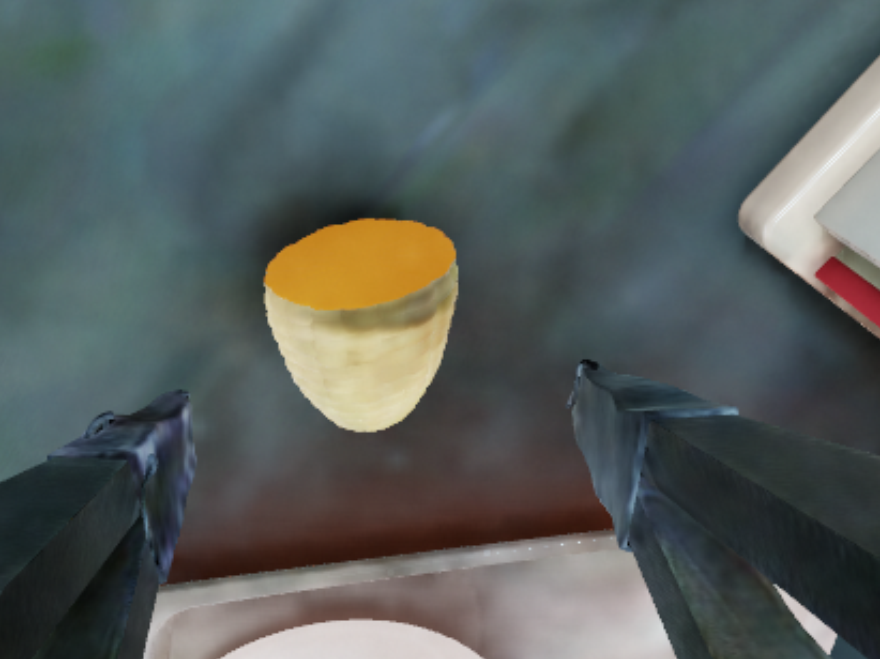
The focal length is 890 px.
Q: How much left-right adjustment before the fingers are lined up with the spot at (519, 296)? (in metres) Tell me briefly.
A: Probably 0.036 m to the right.
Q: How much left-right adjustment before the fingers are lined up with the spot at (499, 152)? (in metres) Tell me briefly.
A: Probably 0.027 m to the right.
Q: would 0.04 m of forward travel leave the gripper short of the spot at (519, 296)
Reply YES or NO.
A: YES
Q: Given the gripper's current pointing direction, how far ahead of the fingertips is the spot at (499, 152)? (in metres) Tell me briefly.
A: Around 0.052 m forward.
